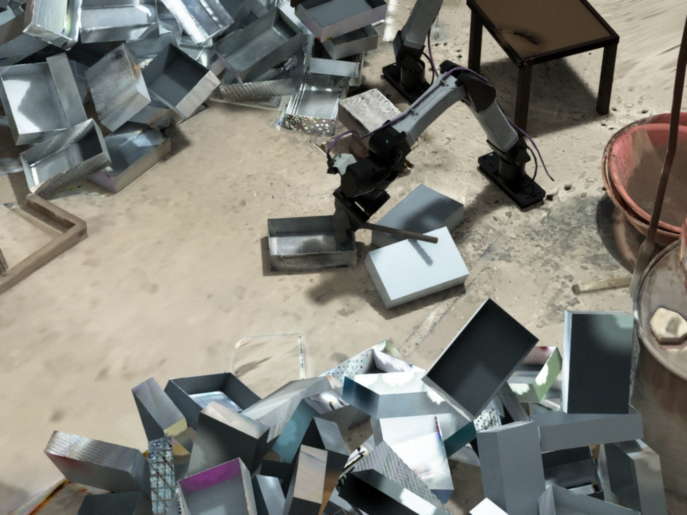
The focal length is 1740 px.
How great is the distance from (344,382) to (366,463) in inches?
8.55

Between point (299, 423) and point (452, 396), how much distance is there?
1.040 ft

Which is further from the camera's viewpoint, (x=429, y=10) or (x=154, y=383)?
(x=429, y=10)

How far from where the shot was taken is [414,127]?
386.4 cm

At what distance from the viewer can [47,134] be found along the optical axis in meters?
4.282

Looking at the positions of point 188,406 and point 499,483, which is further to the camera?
point 188,406

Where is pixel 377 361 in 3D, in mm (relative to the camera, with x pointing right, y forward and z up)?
(73, 3797, -227)

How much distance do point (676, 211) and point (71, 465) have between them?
161.1 centimetres

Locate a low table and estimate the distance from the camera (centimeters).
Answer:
(528, 26), 436.0 centimeters

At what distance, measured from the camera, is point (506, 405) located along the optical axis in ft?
11.546

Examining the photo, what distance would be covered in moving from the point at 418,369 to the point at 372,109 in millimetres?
884

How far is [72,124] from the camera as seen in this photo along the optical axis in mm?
4287

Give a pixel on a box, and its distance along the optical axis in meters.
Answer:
(493, 354), 3.391 meters

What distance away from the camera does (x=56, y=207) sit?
4.163 meters

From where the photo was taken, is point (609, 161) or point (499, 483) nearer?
point (499, 483)

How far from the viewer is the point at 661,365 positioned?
3.439 metres

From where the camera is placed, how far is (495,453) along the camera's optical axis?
128.68 inches

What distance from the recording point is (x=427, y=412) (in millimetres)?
3490

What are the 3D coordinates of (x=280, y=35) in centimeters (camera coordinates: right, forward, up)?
(-16.5, 456.3, 58.2)
